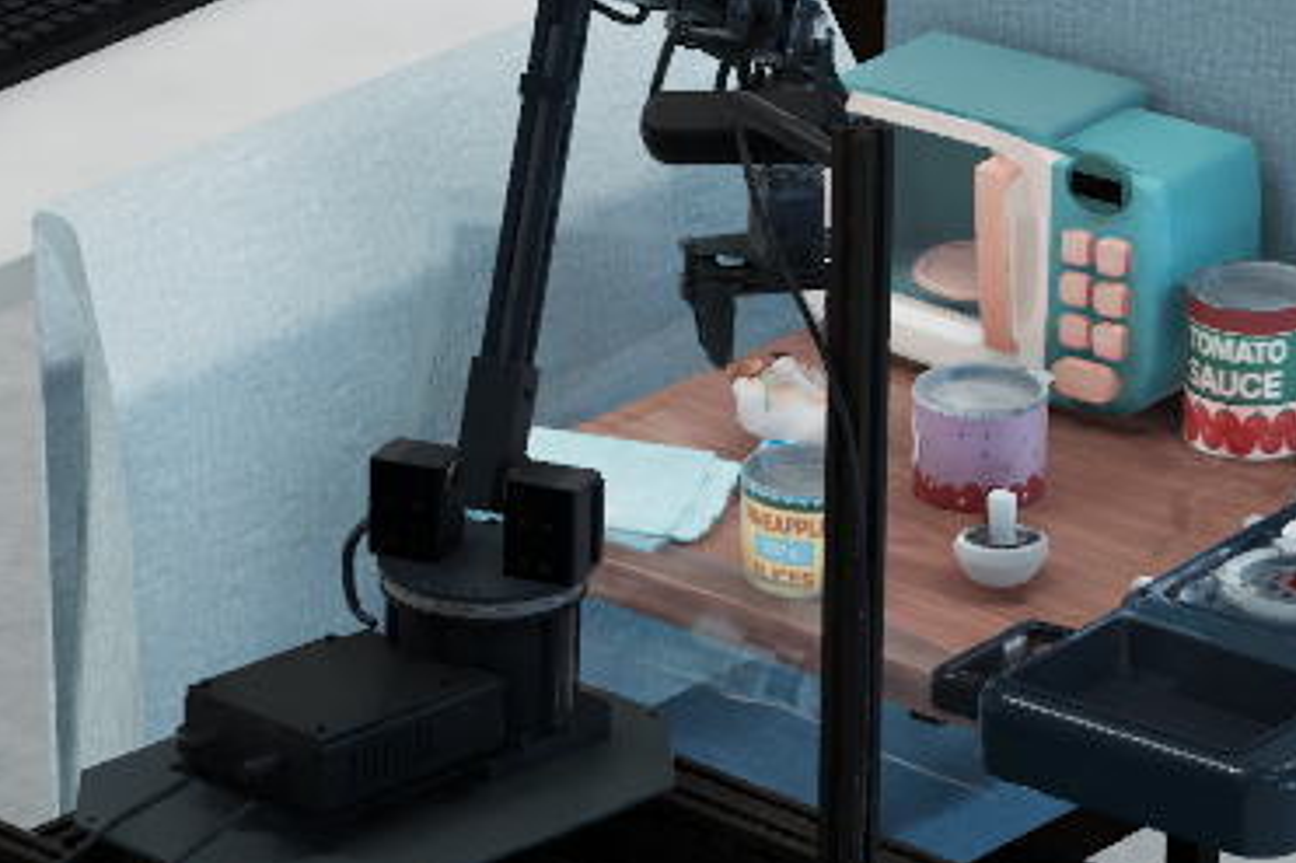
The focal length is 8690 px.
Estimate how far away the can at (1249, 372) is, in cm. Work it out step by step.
Actual span ≈ 10.6 cm
Endpoints: (1246, 461), (1254, 258)
Apparent span = √((1254 − 1246)² + (461 − 258)²) = 203 px
Distance from the camera = focal length × actual span ÷ apparent span = 8690 × 10.6 ÷ 203 = 453.8 cm
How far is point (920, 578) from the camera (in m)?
4.19
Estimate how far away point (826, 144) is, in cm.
372.5
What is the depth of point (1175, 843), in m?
4.58
